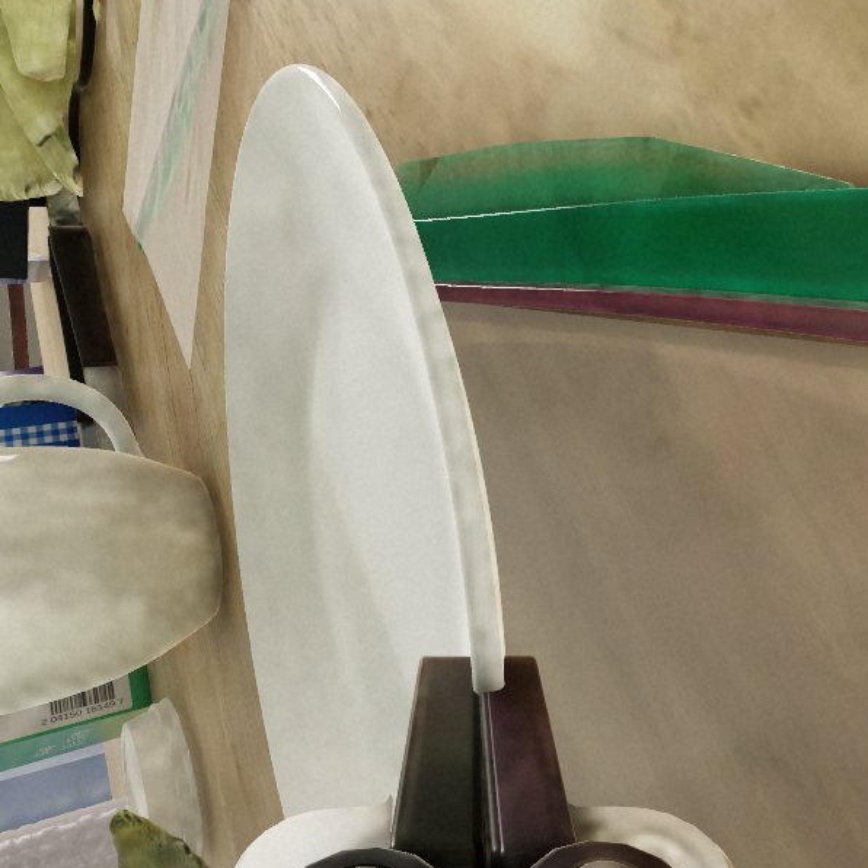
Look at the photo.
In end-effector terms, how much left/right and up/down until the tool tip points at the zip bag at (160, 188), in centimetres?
12.3 cm left; 9.0 cm up
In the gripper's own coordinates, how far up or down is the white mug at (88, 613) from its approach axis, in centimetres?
5.6 cm down
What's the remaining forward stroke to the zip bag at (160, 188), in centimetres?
About 25.6 cm
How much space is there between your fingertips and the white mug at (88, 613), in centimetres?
About 22.3 cm
